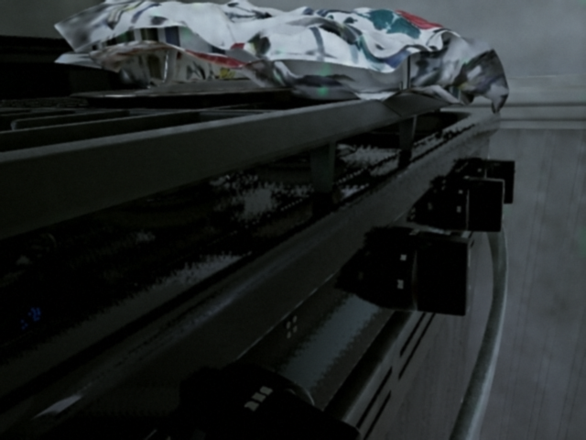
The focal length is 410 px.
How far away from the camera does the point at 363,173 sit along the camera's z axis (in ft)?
0.710

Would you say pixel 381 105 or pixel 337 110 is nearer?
pixel 337 110

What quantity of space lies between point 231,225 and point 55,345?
153mm

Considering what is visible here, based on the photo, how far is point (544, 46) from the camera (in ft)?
1.802

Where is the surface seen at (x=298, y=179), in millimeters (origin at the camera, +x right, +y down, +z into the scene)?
(5, -34, 336)

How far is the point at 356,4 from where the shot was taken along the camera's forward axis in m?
0.670

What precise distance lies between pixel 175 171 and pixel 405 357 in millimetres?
257

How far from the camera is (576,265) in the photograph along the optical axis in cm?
59.6

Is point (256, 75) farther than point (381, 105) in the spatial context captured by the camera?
Yes

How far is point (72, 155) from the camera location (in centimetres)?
8.4

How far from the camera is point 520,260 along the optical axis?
2.087ft

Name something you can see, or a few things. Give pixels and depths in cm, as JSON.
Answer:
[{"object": "floral tea towel", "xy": [309, 49], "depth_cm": 21.2}, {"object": "stove knob", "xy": [411, 269], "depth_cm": 23.0}]

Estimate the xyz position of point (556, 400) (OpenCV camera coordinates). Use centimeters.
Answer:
(43.0, 29.4, 66.6)

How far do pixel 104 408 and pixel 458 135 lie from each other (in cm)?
33.2

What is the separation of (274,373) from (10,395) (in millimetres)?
84

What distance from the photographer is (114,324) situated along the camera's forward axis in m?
0.089

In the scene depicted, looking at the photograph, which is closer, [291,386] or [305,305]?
[291,386]

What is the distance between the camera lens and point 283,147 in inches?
5.09
